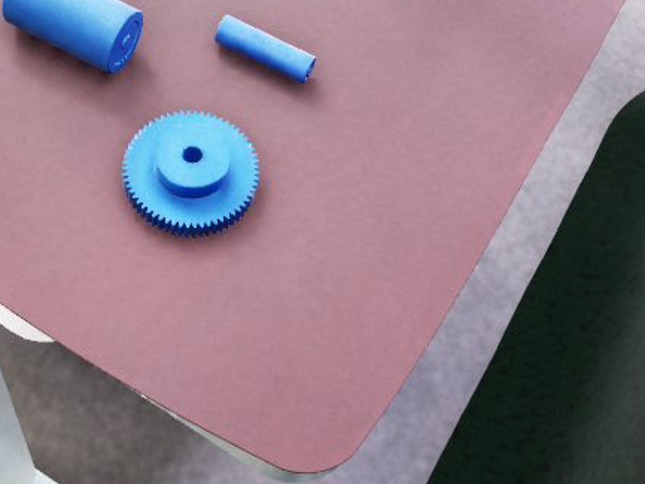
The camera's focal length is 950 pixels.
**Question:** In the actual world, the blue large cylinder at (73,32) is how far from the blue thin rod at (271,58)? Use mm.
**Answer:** 95 mm.

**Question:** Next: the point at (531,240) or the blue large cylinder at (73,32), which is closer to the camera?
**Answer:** The blue large cylinder at (73,32).

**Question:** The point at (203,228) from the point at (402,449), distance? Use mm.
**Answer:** 916 mm.

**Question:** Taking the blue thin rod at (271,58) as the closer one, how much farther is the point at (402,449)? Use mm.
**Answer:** 816 mm.

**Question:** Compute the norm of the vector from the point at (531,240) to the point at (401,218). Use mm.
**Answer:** 1054 mm.

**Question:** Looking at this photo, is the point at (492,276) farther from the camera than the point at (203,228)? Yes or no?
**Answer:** Yes.

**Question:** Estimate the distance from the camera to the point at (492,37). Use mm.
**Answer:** 513 mm.

